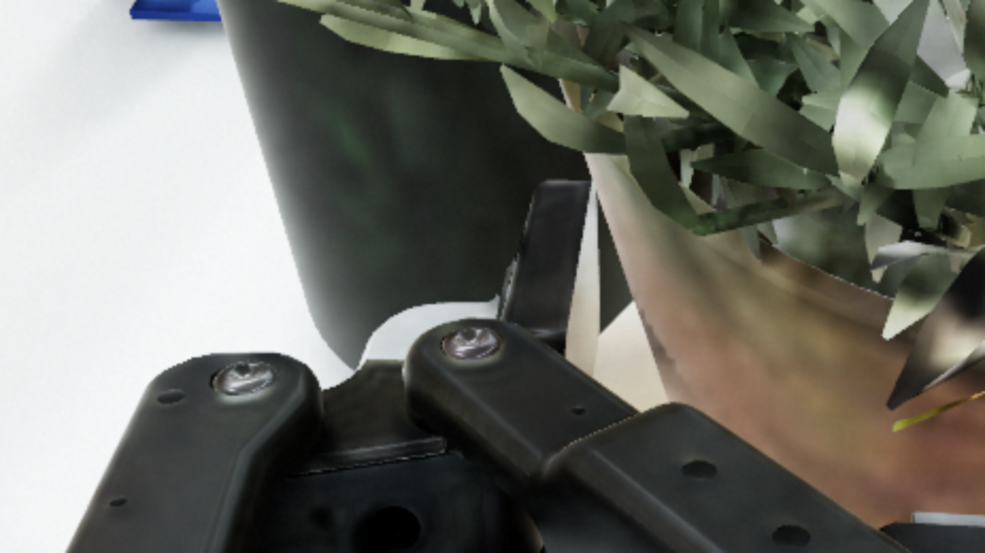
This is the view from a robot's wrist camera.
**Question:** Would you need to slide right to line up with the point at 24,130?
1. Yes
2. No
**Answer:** 2

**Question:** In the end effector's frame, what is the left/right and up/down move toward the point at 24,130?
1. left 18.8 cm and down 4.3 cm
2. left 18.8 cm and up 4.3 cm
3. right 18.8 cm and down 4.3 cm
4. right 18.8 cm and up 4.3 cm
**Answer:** 1

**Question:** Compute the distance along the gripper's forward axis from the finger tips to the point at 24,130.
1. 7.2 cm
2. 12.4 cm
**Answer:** 2

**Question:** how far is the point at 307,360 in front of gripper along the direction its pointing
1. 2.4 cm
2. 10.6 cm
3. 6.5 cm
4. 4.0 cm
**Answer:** 3

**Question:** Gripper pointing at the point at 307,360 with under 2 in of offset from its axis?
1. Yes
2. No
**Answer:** 2

